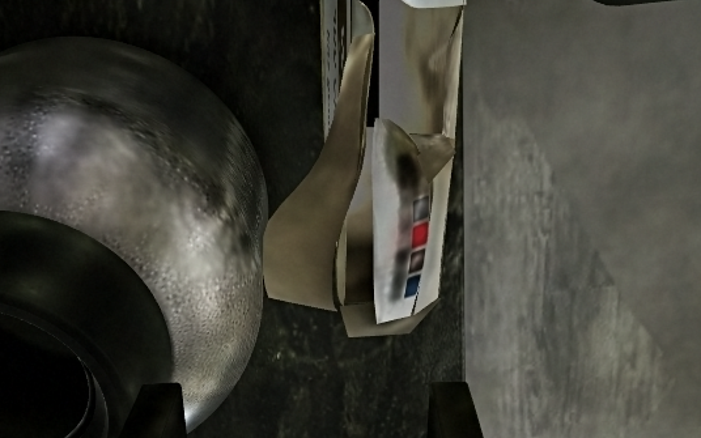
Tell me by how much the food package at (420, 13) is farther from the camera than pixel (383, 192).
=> 4.7 cm
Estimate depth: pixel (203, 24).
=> 33.1 cm
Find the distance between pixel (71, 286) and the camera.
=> 21.2 cm
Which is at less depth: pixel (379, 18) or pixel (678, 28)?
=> Pixel (379, 18)
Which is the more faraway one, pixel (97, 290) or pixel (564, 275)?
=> Pixel (564, 275)
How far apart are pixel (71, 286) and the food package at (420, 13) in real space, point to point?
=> 13.4 cm
